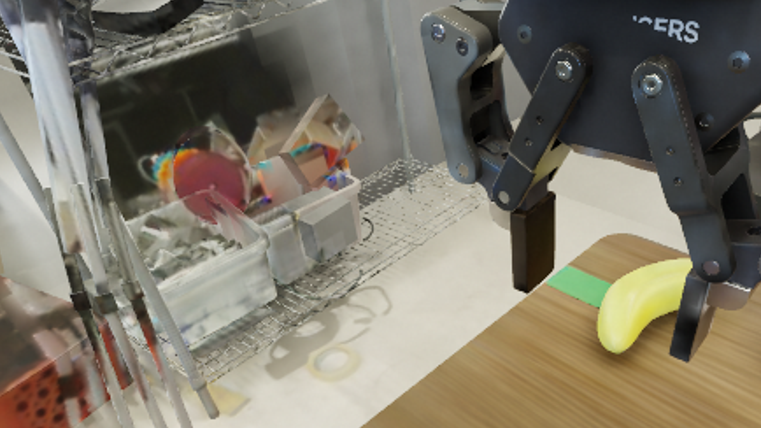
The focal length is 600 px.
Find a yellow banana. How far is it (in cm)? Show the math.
Position in the image: (665, 278)
Endpoints: (624, 275), (658, 317)
Size in pixels = √((658 - 624)² + (317 - 275)²) = 54 px
Physical size ≈ 3.0 cm
Depth = focal length × physical size / size in pixels = 600 × 3.0 / 54 = 33.3 cm
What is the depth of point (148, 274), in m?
1.02
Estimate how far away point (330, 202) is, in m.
1.32
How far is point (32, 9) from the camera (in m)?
0.76
